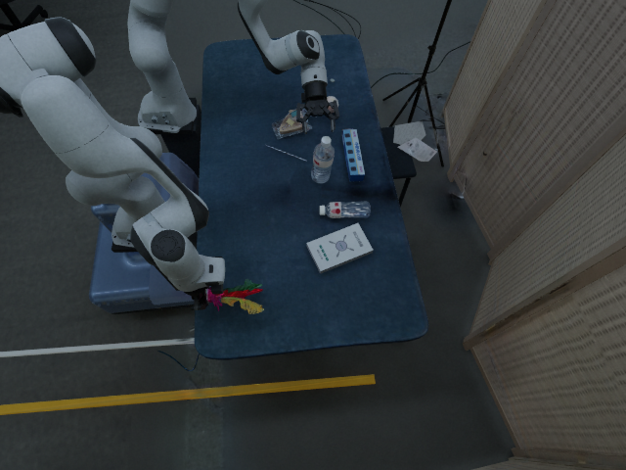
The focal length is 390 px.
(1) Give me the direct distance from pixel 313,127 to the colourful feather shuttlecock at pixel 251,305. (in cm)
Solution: About 78 centimeters.
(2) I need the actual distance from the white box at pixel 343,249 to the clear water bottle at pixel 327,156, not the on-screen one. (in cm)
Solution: About 31 centimeters.
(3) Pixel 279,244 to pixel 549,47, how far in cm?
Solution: About 122 centimeters.
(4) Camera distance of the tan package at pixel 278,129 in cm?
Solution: About 150 centimeters.
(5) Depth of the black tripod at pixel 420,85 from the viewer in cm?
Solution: About 219 centimeters.
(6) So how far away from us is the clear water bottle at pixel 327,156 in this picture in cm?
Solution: About 127 centimeters.
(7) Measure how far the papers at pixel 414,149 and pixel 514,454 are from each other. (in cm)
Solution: About 142 centimeters.
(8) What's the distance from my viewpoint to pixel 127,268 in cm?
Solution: About 172 centimeters.
